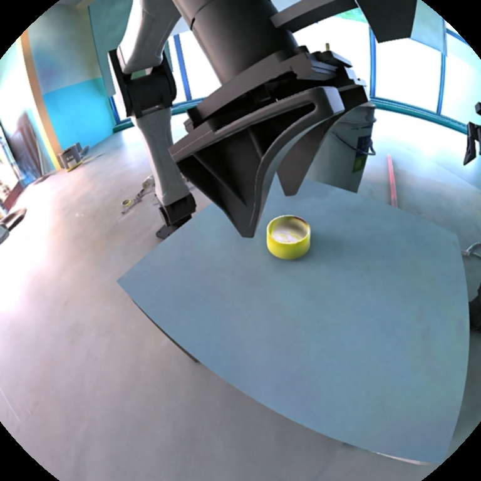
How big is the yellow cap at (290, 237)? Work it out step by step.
Physical size ≈ 3.6 cm
Edges: (266, 237), (310, 237)
Size in the image = 310 − 266 = 44 px
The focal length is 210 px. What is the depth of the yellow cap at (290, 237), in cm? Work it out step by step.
Distance from the camera = focal length × physical size / size in the image = 210 × 3.6 / 44 = 17.2 cm
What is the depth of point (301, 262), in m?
0.166
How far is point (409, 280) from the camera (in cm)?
13.2
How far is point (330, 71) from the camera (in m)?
0.071
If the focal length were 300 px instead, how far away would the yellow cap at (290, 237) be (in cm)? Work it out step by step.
Distance from the camera = focal length × physical size / size in the image = 300 × 3.6 / 44 = 24.5 cm
